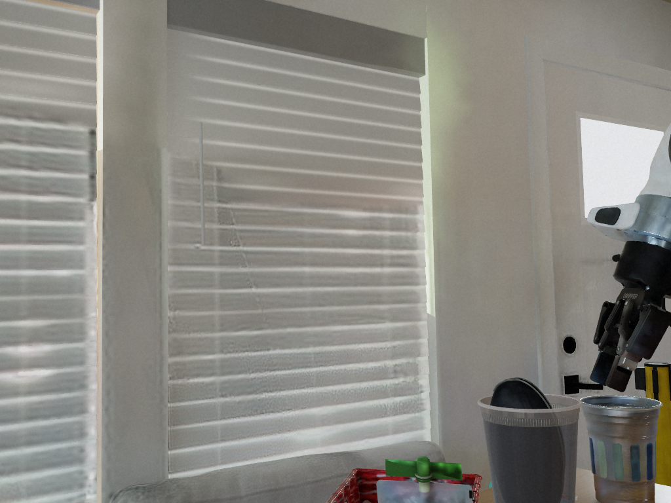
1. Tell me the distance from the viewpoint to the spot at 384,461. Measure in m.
Approx. 1.75 meters
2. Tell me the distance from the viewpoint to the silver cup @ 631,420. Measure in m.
Approx. 0.81 meters
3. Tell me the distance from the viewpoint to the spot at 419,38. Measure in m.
Approx. 2.21 meters
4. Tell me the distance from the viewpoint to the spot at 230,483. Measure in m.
Approx. 1.55 meters
